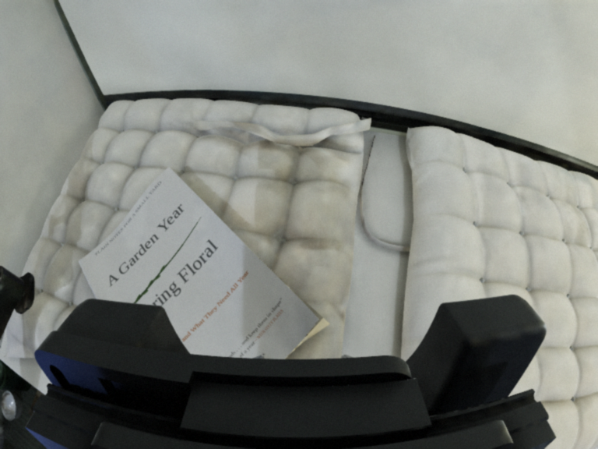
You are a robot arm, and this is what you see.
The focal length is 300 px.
Input: State the distance between the gripper fingertips and the surface at x=426, y=189. Measure in cm. Just the number.
Output: 25
Input: left or right to line up w/ the surface at x=280, y=283?
Output: left
Input: Side offset from my fingertips to the surface at x=251, y=104, in cm?
Output: left: 7
Input: After a 3 centimeters push forward along its pointing axis, is the end effector still shy of the surface at x=280, y=283? Answer yes or no.
Output: Yes.
